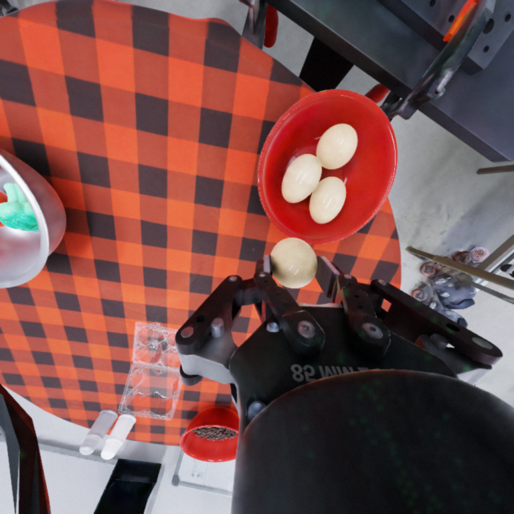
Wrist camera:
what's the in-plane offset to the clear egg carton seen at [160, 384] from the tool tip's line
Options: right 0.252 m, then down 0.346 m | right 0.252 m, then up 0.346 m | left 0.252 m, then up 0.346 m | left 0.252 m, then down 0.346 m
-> left 0.252 m, then down 0.346 m
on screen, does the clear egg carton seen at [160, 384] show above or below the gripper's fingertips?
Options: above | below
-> below
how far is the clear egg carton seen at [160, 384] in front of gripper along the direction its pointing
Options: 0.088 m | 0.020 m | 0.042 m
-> 0.088 m
